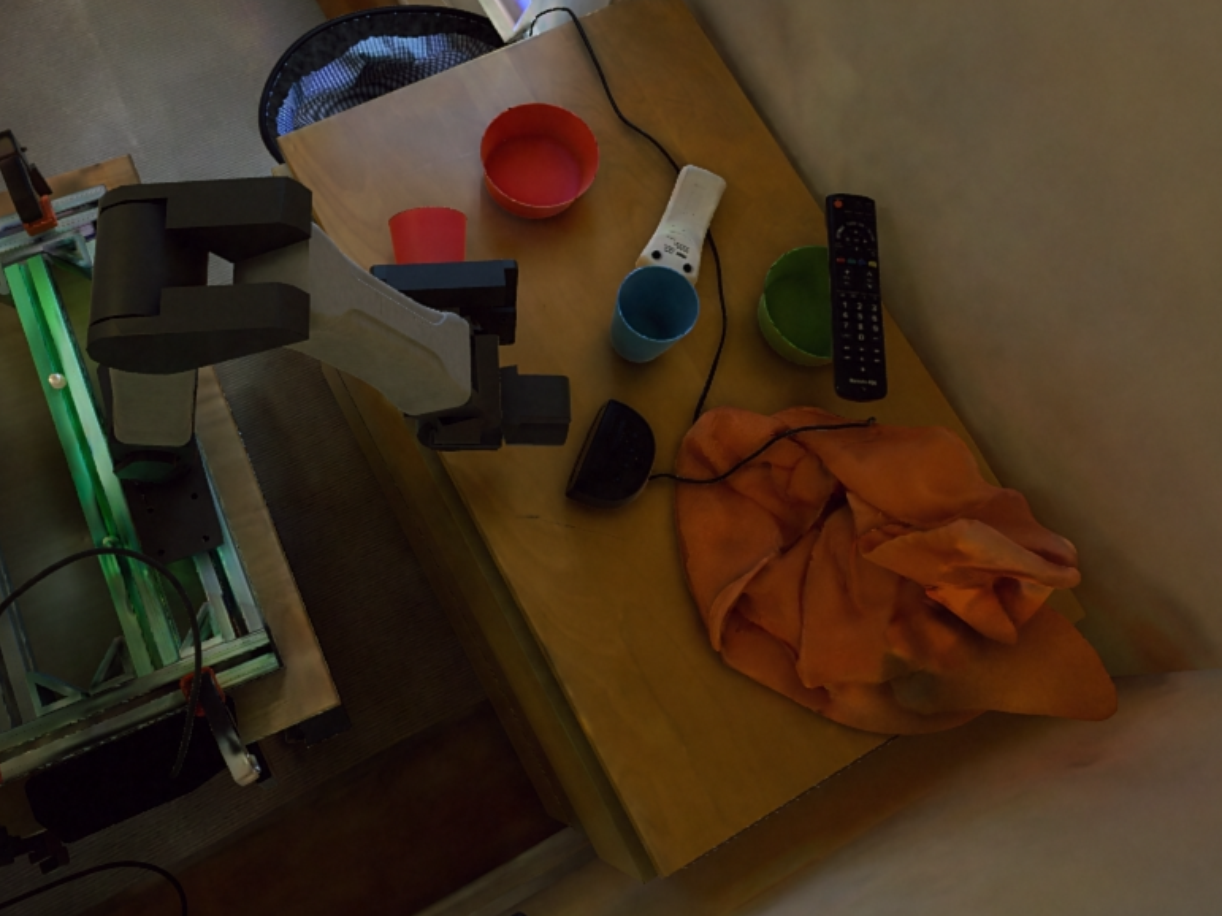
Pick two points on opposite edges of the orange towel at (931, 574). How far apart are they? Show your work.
Actual size ≈ 30.7 cm
Edge pixels: (691, 593), (1077, 564)
Size in the image = √((1077 - 691)² + (593 - 564)²) = 387 px
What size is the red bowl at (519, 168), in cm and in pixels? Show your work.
Actual size ≈ 12.1 cm
Edge pixels: (481, 160), (598, 160)
Size in the image = 598 - 481 = 117 px
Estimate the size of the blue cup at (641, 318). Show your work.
Actual size ≈ 9.8 cm
Edge pixels: (613, 347), (684, 276)
Size in the image = √((684 - 613)² + (347 - 276)²) = 100 px
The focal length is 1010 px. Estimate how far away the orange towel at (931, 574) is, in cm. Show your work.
Depth = focal length · actual size / size in the image = 1010 · 30.7 / 387 = 80.1 cm
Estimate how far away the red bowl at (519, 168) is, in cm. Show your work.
Depth = focal length · actual size / size in the image = 1010 · 12.1 / 117 = 104.5 cm
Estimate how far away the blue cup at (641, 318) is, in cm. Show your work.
Depth = focal length · actual size / size in the image = 1010 · 9.8 / 100 = 99.0 cm
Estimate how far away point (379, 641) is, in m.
1.64
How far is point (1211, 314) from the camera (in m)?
0.74
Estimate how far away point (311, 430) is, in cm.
173.1
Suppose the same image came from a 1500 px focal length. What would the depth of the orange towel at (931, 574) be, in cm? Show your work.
Depth = focal length · actual size / size in the image = 1500 · 30.7 / 387 = 119.0 cm
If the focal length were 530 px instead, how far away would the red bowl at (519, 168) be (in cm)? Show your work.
Depth = focal length · actual size / size in the image = 530 · 12.1 / 117 = 54.8 cm
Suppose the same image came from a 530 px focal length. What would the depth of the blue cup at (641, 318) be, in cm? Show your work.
Depth = focal length · actual size / size in the image = 530 · 9.8 / 100 = 51.9 cm
